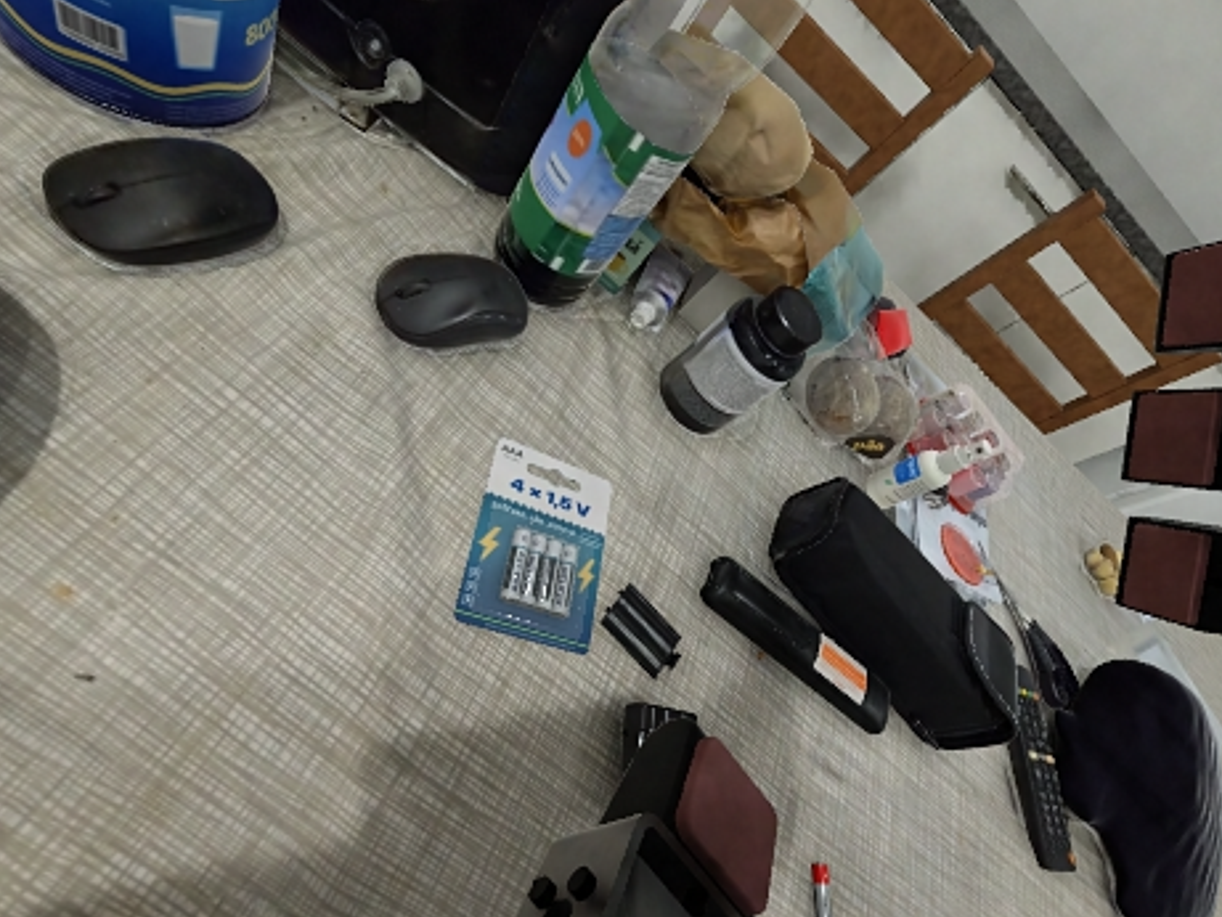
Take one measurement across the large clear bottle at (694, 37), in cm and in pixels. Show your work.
Actual size ~ 7.7 cm
Opposite edges: (625, 0), (758, 72)
Apparent size = sqrt((758 - 625)**2 + (72 - 0)**2) = 151 px
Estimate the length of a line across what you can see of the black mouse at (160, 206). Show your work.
Actual size ~ 6.6 cm
Opposite edges: (155, 138), (165, 267)
Apparent size = sqrt((165 - 155)**2 + (267 - 138)**2) = 129 px
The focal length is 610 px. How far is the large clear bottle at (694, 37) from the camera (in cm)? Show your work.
Distance = focal length * actual size / apparent size = 610 * 7.7 / 151 = 31.1 cm
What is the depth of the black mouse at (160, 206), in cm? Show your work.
Distance = focal length * actual size / apparent size = 610 * 6.6 / 129 = 31.2 cm
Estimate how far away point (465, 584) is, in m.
0.34
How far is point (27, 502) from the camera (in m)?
0.26
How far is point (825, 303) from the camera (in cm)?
51.5
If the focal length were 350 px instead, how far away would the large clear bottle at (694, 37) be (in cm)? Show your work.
Distance = focal length * actual size / apparent size = 350 * 7.7 / 151 = 17.8 cm
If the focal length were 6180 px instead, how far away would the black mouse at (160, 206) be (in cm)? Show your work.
Distance = focal length * actual size / apparent size = 6180 * 6.6 / 129 = 316.2 cm
